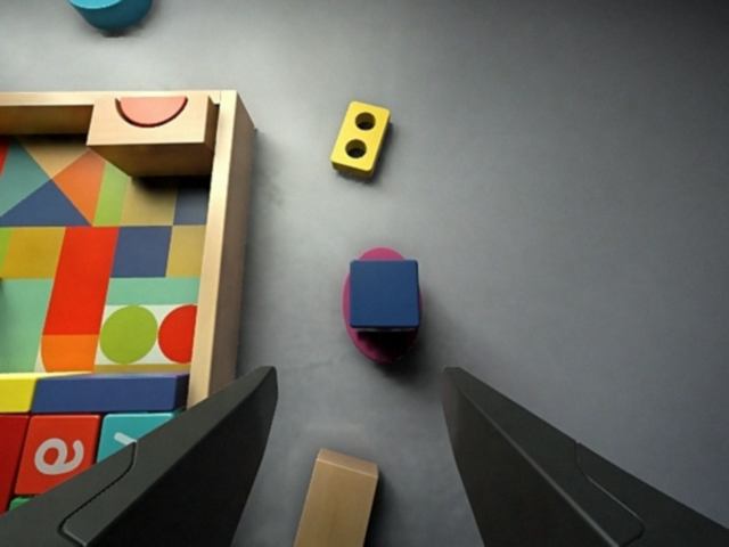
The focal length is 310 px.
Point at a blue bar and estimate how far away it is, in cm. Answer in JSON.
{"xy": [156, 383], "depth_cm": 13.0}
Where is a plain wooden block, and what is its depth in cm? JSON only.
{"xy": [347, 482], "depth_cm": 14.0}
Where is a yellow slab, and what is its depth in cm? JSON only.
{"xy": [370, 115], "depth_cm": 19.3}
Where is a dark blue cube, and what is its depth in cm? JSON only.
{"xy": [393, 305], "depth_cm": 12.8}
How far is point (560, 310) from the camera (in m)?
0.17
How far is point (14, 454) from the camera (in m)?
0.12
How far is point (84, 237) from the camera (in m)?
0.18
